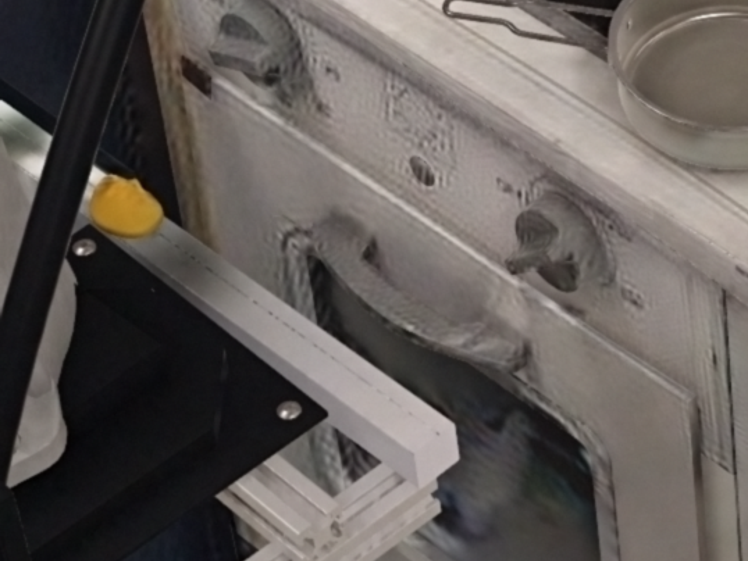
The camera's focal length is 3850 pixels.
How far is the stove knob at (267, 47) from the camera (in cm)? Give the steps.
Actual size ≈ 4.2 cm
Endpoints: (219, 24), (304, 66)
Apparent size = √((304 − 219)² + (66 − 24)²) = 95 px
Distance from the camera = focal length × actual size ÷ apparent size = 3850 × 4.2 ÷ 95 = 170.2 cm
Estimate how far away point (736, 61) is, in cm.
151.5
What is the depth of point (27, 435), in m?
1.338
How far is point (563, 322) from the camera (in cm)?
158.2
